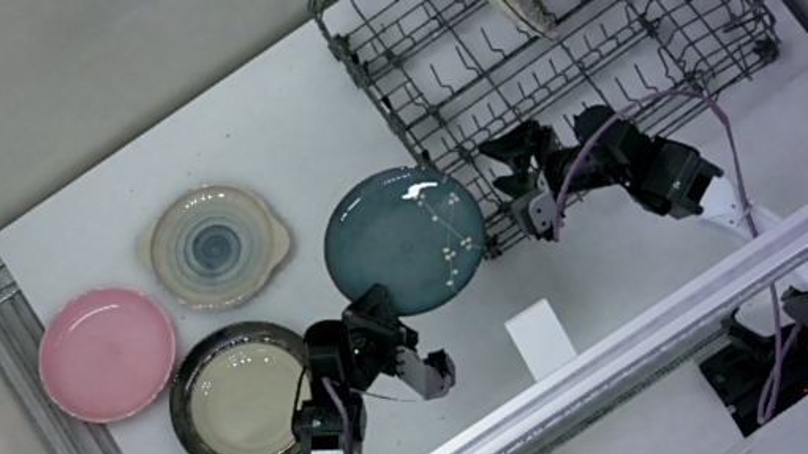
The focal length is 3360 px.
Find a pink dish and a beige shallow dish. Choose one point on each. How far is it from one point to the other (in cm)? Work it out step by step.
Pink dish: pixel (114, 378), depth ≈ 472.2 cm
Beige shallow dish: pixel (211, 242), depth ≈ 473.9 cm
Gap in the image plane ≈ 23.5 cm
Depth gap = 473.9 − 472.2 = 1.7 cm
Straight-line distance = √(gap in the image plane² + depth gap²) = √(23.5² + 1.7²) = 23.6 cm
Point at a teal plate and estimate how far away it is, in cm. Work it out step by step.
Position in the image: (389, 215)
Edges: (330, 215), (480, 263)
Size in the image = √((480 − 330)² + (263 − 215)²) = 157 px
Real size ≈ 21.4 cm
Depth = focal length × real size ÷ size in the image = 3360 × 21.4 ÷ 157 = 458.0 cm
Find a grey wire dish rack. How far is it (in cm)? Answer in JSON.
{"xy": [354, 73], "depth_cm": 468.1}
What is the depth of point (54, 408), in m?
4.76
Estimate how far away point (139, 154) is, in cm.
482.1
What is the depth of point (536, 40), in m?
4.67
